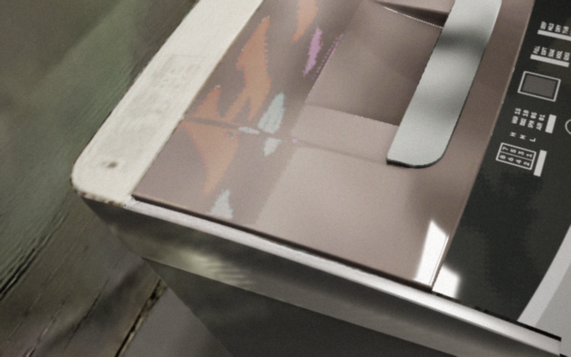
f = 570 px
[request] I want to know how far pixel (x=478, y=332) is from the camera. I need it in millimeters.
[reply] 377mm.
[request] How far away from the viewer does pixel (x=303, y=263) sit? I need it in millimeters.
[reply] 414mm.
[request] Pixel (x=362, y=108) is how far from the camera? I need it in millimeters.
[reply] 502mm.
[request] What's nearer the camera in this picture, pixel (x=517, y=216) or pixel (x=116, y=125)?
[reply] Pixel (x=517, y=216).
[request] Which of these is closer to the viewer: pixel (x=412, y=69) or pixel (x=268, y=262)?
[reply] Pixel (x=268, y=262).
